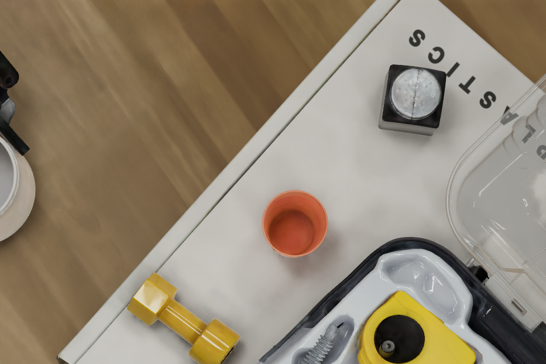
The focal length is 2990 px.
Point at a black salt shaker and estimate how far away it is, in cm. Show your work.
Position in the image: (401, 98)
Endpoints: (382, 95), (442, 104)
Apparent span = sqrt((442 - 382)**2 + (104 - 95)**2) = 61 px
Physical span ~ 3.8 cm
Depth = focal length * physical span / apparent span = 2990 * 3.8 / 61 = 186.3 cm
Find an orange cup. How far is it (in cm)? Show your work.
Position in the image: (289, 222)
Endpoints: (271, 200), (318, 246)
Apparent span = sqrt((318 - 271)**2 + (246 - 200)**2) = 66 px
Physical span ~ 4.0 cm
Depth = focal length * physical span / apparent span = 2990 * 4.0 / 66 = 181.2 cm
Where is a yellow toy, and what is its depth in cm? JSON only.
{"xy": [400, 357], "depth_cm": 178.8}
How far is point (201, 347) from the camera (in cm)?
181.9
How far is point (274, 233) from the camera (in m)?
1.85
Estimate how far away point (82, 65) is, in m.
1.97
